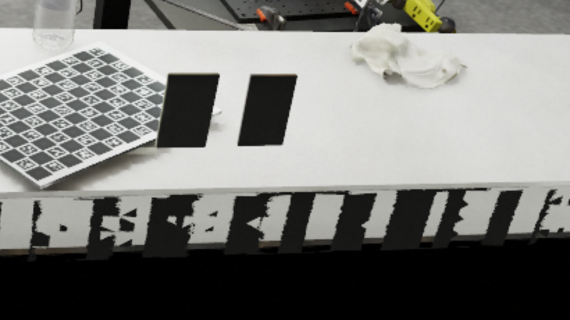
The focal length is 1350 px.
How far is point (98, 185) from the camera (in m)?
2.022
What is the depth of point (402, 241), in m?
2.005
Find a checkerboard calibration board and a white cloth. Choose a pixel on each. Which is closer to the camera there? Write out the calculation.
Checkerboard calibration board: at (59, 120), depth ≈ 211.9 cm
White cloth: at (395, 57), depth ≈ 243.7 cm
Depths: 211.9 < 243.7
Closer to the camera: checkerboard calibration board
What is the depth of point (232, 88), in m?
2.306
